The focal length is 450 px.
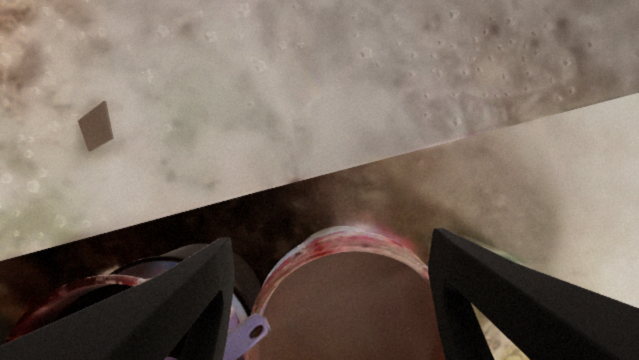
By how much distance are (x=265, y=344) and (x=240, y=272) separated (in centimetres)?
24.9

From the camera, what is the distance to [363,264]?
690 mm

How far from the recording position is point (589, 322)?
0.059m

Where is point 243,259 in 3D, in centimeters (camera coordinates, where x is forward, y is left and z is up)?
(104.0, 17.6, -18.3)

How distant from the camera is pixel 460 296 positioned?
109 millimetres

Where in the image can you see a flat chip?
(92, 124)

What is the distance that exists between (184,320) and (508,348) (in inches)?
31.40

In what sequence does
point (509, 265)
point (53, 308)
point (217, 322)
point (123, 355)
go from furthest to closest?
point (53, 308)
point (217, 322)
point (509, 265)
point (123, 355)

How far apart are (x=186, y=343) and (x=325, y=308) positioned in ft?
2.016

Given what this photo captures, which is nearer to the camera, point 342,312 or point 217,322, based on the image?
point 217,322

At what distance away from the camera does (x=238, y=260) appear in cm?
99.7

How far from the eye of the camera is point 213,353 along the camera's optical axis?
0.103 metres

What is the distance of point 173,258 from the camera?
783mm

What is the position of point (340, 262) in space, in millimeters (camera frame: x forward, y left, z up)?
(691, -33, -126)

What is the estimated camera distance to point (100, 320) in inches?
2.61

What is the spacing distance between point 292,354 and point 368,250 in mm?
213

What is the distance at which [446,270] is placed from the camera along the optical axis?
0.106m

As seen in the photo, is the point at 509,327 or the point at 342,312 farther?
the point at 342,312
